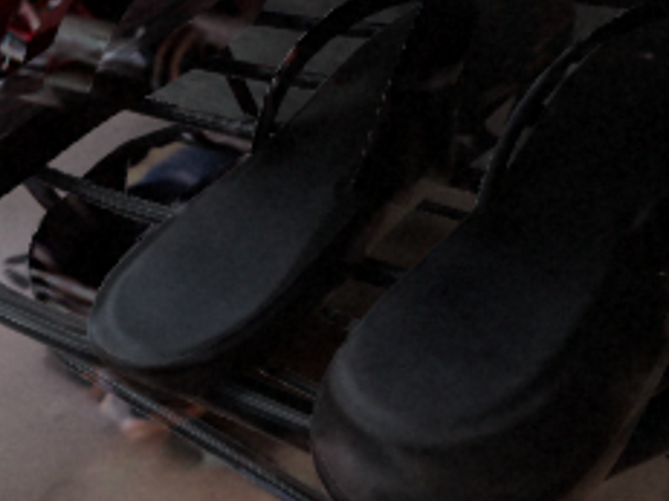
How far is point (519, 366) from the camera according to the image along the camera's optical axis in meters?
0.14

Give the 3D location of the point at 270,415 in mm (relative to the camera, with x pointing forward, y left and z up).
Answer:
(179, 18, -51)

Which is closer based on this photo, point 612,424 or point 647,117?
point 612,424

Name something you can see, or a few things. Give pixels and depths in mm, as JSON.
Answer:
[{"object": "dark maroon sandal", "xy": [114, 53], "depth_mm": 376}, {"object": "black sandal", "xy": [401, 85], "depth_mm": 215}]

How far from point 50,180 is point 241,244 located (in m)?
0.18

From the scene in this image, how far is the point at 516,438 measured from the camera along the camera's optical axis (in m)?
0.13

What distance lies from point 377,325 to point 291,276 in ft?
0.13

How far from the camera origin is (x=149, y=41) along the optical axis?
0.37 m

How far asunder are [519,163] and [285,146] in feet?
0.33

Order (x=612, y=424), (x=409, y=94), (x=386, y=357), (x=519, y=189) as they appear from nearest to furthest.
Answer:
(x=612, y=424) < (x=386, y=357) < (x=519, y=189) < (x=409, y=94)

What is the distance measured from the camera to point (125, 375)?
0.640 ft

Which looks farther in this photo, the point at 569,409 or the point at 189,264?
the point at 189,264

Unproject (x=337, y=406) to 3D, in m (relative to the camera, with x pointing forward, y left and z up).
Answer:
(0.154, -0.002, -0.042)

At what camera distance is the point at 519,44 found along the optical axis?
25.9 cm

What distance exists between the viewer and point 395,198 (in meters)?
0.22

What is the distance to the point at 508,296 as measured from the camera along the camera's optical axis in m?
0.16

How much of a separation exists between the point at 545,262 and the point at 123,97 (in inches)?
11.13

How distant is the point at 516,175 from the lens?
0.650ft
